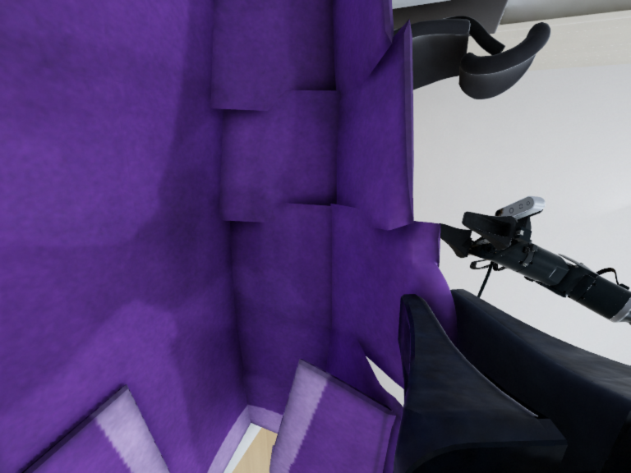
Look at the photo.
What distance separates the spot at <403, 40> from the camera?
A. 90 millimetres
B. 134 millimetres
C. 198 millimetres
B. 134 millimetres
What distance separates the spot at <356, 104> from the camera?
A. 343 millimetres
B. 176 millimetres
C. 669 millimetres
B. 176 millimetres
What distance separates the spot at <366, 84> from the camera?
A. 76 millimetres
B. 164 millimetres
B. 164 millimetres
What distance separates the spot at <172, 419> from the camera?
A. 94 millimetres
B. 195 millimetres
B. 195 millimetres
